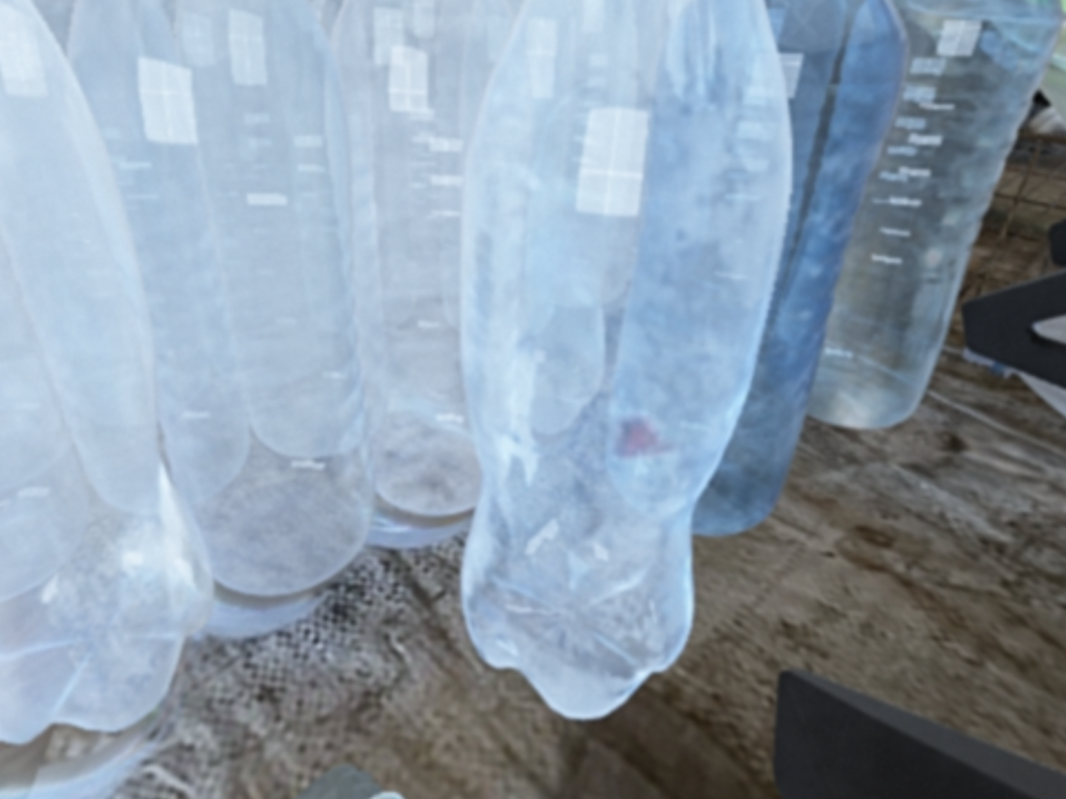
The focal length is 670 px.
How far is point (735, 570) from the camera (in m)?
0.223
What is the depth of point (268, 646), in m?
0.201
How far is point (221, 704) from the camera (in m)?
0.186
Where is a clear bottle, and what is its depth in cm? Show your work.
Pixel: (604, 432)
Endpoints: (467, 156), (792, 156)
Apparent size = 792 - 467 = 325 px
Real size ≈ 5.6 cm
Distance = focal length * real size / apparent size = 670 * 5.6 / 325 = 11.5 cm
